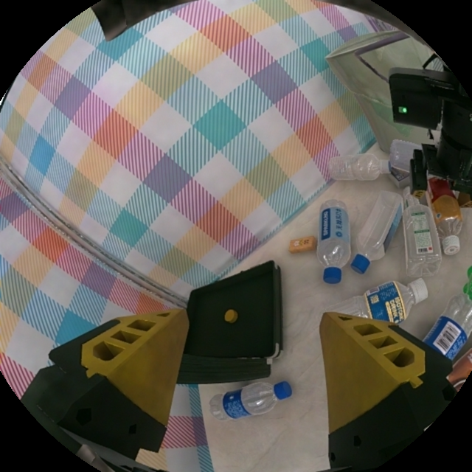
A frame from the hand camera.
sideways move to the spot at pixel 403,317: right 7.7 in
closest to claw, the plastic bottle @ 334,244 or the black case @ 219,350: the plastic bottle
forward TCP travel left to the clear plastic bottle @ 265,395: 1.7 in
Tool tip up/down in camera frame to the clear plastic bottle @ 265,395: down
sideways move to the clear plastic bottle @ 265,395: right 1.3 in
the spot at pixel 196,365 sideways distance from gripper: left 2.1 in
